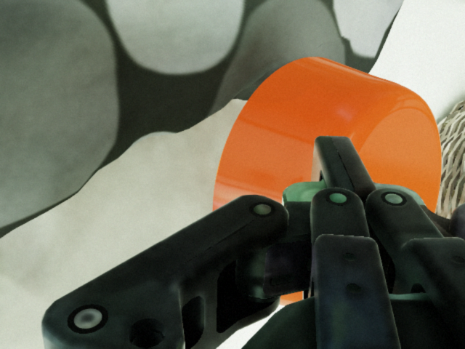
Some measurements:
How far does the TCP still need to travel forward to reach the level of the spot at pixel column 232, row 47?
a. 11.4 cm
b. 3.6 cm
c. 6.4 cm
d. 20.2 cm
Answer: c. 6.4 cm
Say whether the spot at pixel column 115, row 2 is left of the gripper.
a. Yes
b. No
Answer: a. Yes
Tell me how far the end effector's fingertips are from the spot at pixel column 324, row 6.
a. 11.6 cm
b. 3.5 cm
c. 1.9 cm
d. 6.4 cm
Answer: a. 11.6 cm
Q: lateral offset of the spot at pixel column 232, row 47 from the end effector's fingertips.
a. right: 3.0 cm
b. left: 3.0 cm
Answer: b. left: 3.0 cm
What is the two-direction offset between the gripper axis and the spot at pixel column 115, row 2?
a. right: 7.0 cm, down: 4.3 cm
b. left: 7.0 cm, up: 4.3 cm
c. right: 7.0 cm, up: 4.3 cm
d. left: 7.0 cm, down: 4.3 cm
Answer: b. left: 7.0 cm, up: 4.3 cm
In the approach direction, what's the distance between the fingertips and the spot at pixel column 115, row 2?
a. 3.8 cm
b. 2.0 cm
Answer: a. 3.8 cm
